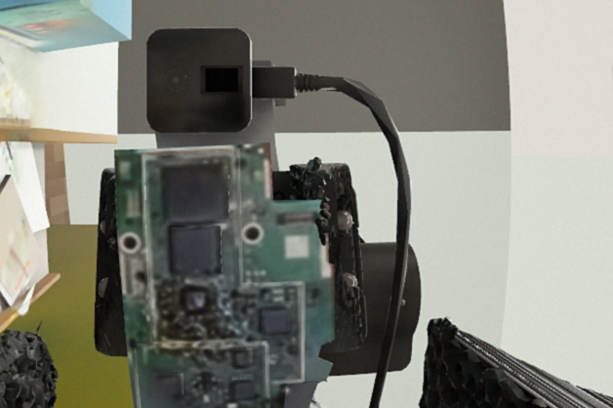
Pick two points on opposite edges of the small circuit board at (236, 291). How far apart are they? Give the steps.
Physical size: about 4.6 cm
Edge pixels: (122, 297), (334, 286)
Apparent size = sqrt((334 - 122)^2 + (297 - 286)^2) = 212 px
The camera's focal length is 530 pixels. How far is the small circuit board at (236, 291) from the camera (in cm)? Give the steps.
Depth = focal length * physical size / apparent size = 530 * 4.6 / 212 = 11.5 cm
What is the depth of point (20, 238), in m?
0.48
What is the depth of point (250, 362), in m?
0.11
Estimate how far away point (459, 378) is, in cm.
7.5
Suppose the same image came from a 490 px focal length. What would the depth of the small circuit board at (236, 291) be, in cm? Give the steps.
Depth = focal length * physical size / apparent size = 490 * 4.6 / 212 = 10.6 cm
